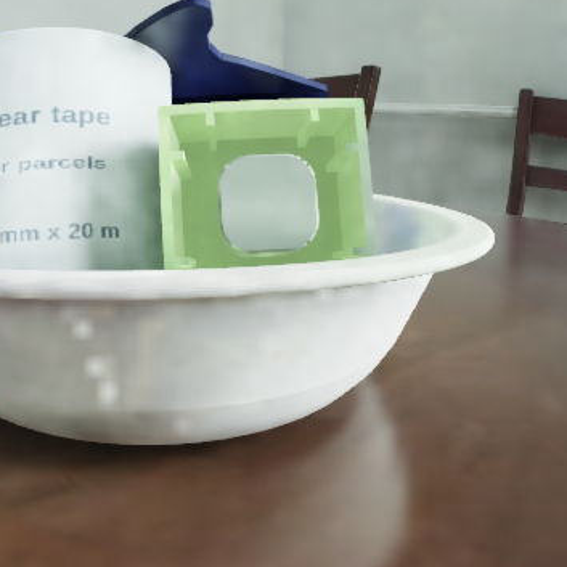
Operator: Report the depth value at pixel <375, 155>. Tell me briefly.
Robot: Roughly 48.6 inches from the viewpoint.
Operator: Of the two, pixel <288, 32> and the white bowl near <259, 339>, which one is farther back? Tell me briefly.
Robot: Pixel <288, 32> is the more distant one.
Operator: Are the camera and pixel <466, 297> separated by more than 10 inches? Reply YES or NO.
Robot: NO.
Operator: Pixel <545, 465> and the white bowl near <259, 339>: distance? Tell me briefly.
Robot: I get 2.2 inches.
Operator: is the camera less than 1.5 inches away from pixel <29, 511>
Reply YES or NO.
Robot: NO.
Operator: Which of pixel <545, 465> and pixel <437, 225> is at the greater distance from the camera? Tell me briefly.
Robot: Pixel <437, 225> lies farther out.
